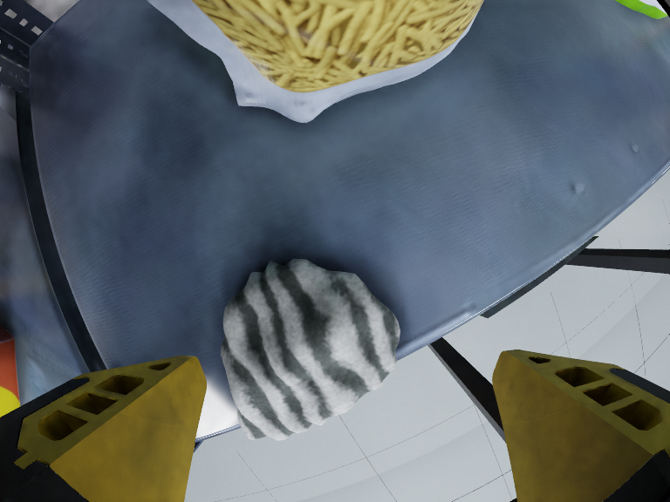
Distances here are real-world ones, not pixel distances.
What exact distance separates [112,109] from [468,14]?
21.2 centimetres

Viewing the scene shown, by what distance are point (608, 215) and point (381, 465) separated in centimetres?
167.0

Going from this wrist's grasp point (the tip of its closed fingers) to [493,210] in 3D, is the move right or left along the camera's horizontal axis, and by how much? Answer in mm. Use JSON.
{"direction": "right", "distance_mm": 79}

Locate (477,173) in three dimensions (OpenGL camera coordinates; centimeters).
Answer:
(7.6, 4.1, -15.6)

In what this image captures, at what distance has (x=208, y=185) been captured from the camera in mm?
161

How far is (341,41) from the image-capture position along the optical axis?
92 mm

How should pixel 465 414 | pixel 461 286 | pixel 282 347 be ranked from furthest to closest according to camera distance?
pixel 465 414
pixel 461 286
pixel 282 347

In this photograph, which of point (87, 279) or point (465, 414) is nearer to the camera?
point (87, 279)

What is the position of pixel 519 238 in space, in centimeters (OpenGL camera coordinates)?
(10.0, 0.7, -15.6)

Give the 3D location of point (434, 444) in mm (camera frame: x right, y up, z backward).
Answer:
(506, -978, -1376)

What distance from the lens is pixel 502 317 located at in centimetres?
136.0

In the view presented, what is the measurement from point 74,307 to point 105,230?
0.078m

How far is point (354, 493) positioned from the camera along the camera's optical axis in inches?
54.96

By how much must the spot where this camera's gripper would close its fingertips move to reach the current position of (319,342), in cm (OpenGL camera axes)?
(-1.1, -0.2, -4.2)

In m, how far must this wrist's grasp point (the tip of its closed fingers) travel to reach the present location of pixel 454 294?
0.089

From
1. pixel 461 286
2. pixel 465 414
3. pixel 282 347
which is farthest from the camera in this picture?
pixel 465 414

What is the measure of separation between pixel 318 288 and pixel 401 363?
1.369 metres

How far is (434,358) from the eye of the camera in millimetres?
1373

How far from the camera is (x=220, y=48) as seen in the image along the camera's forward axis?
9.9 centimetres

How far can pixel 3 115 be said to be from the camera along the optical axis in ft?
0.560

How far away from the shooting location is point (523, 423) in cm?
7.0

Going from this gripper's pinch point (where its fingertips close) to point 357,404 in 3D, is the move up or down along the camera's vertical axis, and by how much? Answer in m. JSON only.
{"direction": "down", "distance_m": 0.682}

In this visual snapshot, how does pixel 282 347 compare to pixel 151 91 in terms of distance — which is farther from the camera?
pixel 151 91

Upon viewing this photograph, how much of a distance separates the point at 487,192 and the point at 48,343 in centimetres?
31.7

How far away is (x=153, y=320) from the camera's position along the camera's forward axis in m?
0.163

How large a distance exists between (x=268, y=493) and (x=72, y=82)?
6.367 ft
